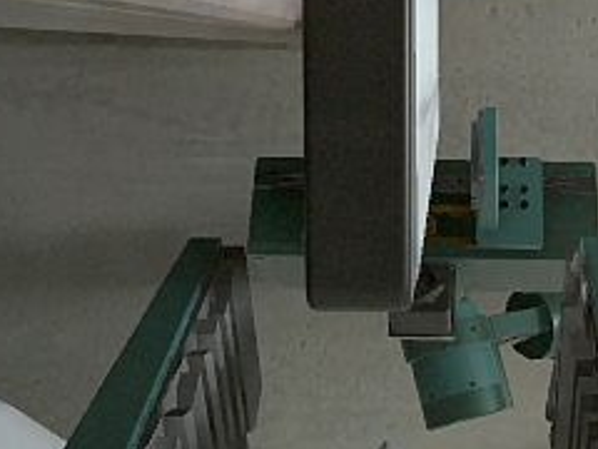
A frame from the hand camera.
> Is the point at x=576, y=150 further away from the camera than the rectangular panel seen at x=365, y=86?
yes
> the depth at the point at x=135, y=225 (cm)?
Roughly 108.4 cm from the viewpoint.
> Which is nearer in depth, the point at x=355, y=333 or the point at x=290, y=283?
Going with the point at x=290, y=283.
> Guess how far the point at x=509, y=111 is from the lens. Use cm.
About 98.6 cm from the camera.
